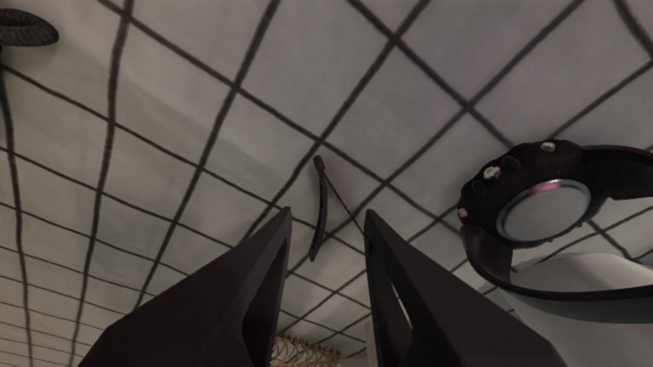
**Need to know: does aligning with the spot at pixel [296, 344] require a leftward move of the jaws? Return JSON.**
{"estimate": true}

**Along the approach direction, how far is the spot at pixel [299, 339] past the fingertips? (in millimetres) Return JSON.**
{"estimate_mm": 11}

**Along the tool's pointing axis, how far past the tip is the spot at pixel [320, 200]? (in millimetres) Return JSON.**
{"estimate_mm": 7}

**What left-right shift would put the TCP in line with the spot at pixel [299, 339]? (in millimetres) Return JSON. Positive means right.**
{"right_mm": -25}

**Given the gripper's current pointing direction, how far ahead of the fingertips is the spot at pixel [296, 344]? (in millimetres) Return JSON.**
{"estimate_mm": 6}

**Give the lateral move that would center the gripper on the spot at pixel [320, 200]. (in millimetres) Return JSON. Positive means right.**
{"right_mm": -4}

